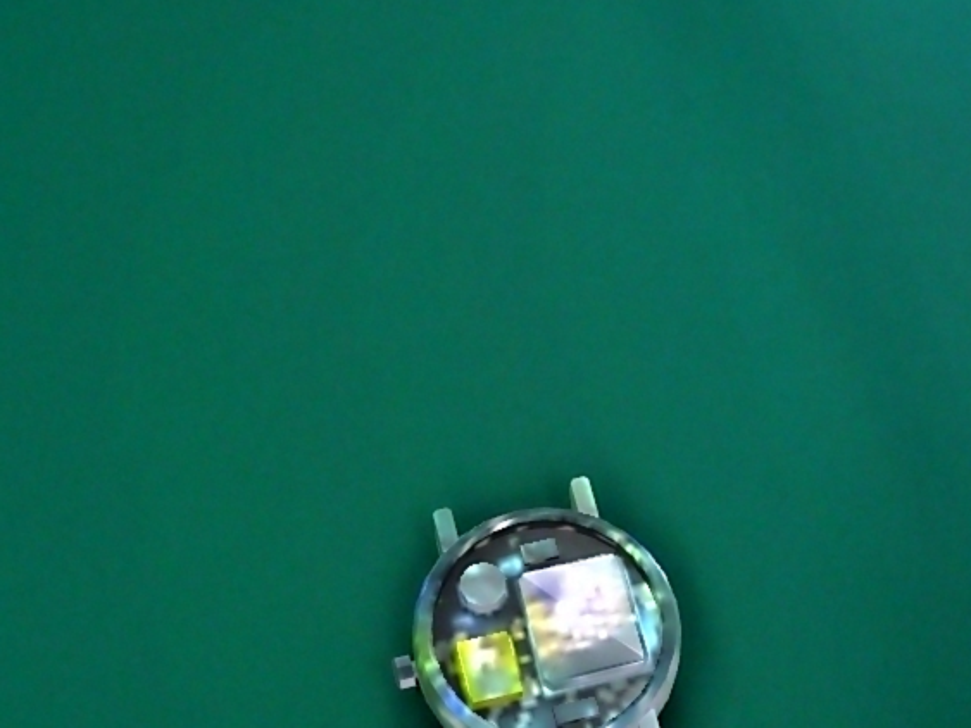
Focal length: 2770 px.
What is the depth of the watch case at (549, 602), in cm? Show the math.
Actual size ≈ 3.6 cm
Endpoints: (417, 602), (675, 602)
Apparent size = 675 − 417 = 258 px
Depth = focal length × actual size / apparent size = 2770 × 3.6 / 258 = 38.7 cm
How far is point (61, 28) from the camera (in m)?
0.437
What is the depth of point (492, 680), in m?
0.379
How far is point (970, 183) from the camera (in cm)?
42.7
